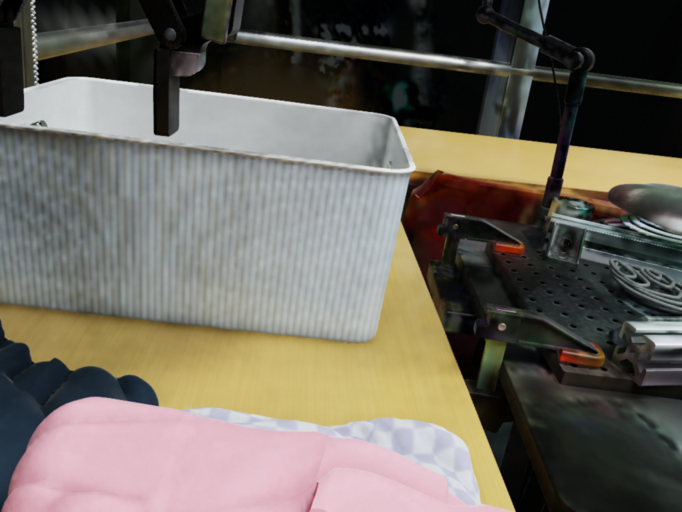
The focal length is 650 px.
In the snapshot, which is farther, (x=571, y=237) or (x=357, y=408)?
(x=571, y=237)

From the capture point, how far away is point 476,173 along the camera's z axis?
4.165 feet

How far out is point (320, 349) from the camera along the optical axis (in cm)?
56.3

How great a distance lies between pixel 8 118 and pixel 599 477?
0.589 meters

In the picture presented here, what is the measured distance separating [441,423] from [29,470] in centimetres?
30.6

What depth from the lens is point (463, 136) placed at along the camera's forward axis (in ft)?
5.392

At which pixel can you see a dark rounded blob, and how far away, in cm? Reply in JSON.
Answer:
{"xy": [652, 213], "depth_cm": 76.3}

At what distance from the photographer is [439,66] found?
1.681m

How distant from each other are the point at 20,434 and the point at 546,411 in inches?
14.02

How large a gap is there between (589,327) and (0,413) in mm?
492

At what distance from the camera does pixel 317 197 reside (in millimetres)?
524

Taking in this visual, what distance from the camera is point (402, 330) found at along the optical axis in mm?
615

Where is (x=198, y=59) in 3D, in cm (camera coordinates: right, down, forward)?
(-6.3, -8.6, 28.6)

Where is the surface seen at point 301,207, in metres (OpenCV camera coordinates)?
(-0.032, -0.039, 0.528)

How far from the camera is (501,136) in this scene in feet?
5.744

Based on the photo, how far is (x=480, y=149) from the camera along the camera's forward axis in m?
1.513

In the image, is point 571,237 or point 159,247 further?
point 571,237

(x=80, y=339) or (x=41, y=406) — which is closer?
(x=41, y=406)
